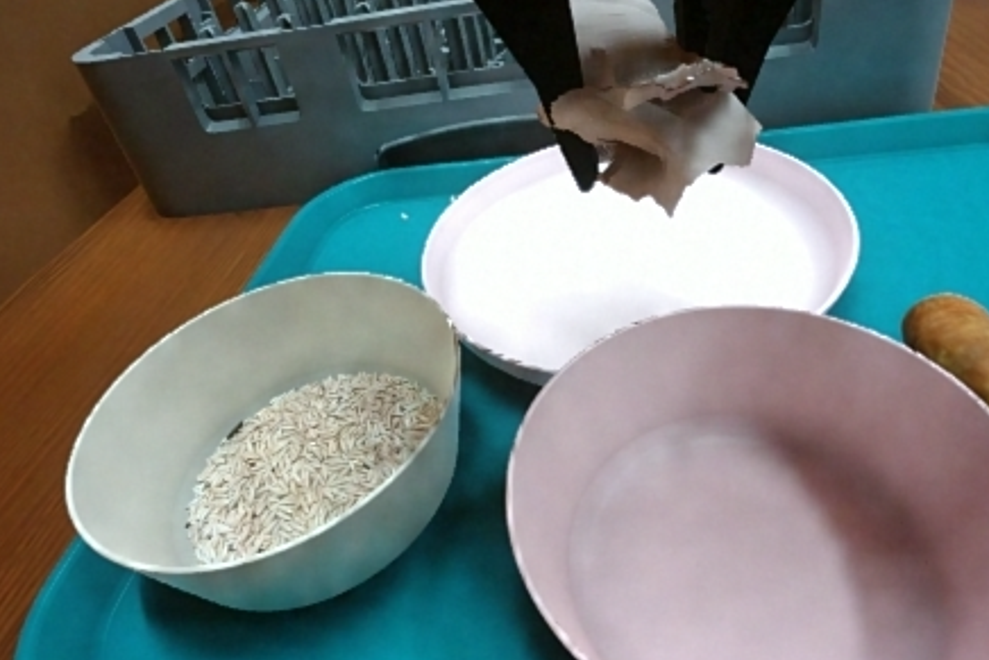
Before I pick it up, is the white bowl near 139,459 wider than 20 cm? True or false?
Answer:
false
